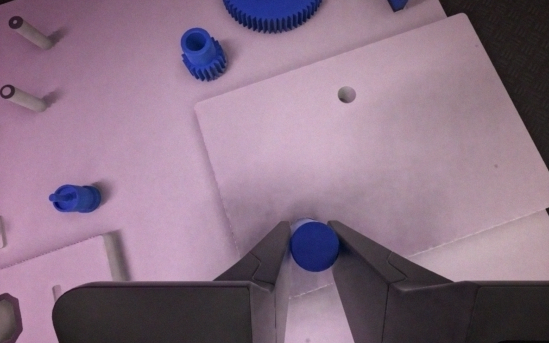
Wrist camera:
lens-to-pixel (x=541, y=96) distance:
14.7 centimetres
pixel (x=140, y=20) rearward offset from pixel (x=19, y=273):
3.0 centimetres
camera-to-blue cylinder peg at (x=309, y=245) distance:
8.4 centimetres
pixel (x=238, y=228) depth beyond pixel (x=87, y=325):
8.5 centimetres
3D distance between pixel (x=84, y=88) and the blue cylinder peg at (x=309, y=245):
15.8 centimetres
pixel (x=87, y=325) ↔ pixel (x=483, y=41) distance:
21.6 centimetres
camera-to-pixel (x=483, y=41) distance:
15.4 centimetres
